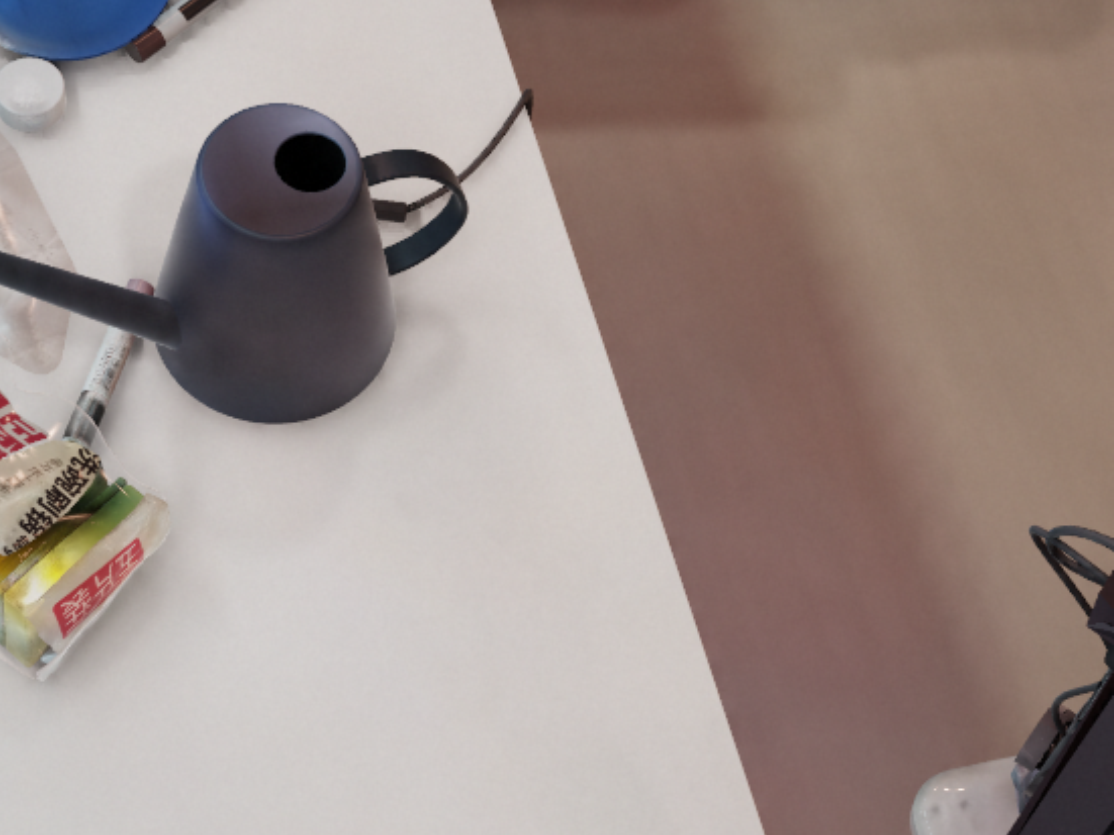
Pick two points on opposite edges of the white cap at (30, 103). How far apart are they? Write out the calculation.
True size ≈ 4.7 cm
Edge pixels: (30, 58), (30, 130)
Apparent size = 130 - 58 = 72 px
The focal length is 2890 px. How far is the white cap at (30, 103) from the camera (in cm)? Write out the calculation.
Distance = focal length · true size / apparent size = 2890 · 4.7 / 72 = 188.7 cm
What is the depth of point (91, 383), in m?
1.70
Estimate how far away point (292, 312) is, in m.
1.63
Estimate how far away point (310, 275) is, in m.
1.61
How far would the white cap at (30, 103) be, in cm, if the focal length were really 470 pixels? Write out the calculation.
Distance = focal length · true size / apparent size = 470 · 4.7 / 72 = 30.7 cm
